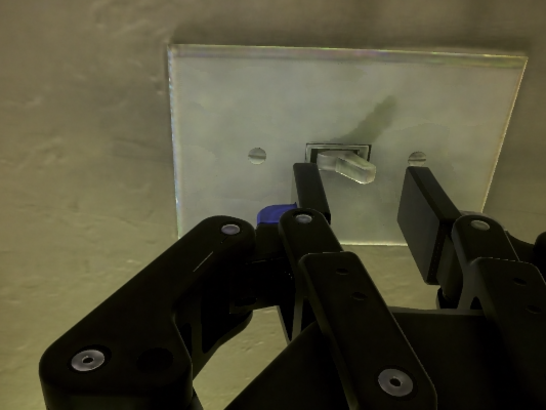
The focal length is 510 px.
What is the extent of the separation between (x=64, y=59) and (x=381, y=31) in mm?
109

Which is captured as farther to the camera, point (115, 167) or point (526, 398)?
point (115, 167)

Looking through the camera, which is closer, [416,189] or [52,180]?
[416,189]

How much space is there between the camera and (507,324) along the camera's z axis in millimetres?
88

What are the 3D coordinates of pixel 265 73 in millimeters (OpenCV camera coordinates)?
(-2, -45, 175)

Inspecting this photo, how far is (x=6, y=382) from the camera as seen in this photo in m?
0.256

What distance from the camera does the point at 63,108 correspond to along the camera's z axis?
0.602ft

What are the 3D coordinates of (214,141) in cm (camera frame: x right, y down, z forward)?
(-2.2, -2.3, 18.8)

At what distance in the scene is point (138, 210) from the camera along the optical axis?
0.206m

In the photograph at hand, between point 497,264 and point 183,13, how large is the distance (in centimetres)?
12.4

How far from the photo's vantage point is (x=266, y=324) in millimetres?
240

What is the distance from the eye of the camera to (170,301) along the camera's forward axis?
9.5cm

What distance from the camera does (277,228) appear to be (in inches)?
5.18

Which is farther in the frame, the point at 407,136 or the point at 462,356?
the point at 407,136

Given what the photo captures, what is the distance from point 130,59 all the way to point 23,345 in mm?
153

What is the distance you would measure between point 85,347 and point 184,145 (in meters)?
0.114

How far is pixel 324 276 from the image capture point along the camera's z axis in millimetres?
96

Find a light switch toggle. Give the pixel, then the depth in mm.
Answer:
(354,162), 186 mm
